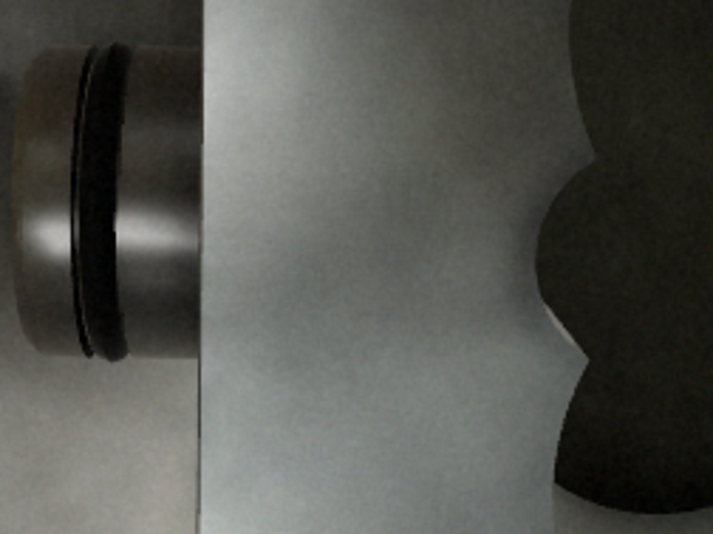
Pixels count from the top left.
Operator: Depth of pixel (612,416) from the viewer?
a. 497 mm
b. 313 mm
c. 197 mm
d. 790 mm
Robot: c. 197 mm
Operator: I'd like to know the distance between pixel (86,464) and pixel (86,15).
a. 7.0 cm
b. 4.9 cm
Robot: b. 4.9 cm
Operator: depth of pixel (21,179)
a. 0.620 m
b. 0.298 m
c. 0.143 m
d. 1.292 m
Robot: c. 0.143 m
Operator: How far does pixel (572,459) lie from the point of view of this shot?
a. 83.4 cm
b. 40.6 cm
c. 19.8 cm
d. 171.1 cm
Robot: c. 19.8 cm
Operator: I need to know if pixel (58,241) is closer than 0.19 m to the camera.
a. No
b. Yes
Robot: b. Yes
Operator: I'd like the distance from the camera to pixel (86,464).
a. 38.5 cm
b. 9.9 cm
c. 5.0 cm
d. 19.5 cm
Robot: d. 19.5 cm
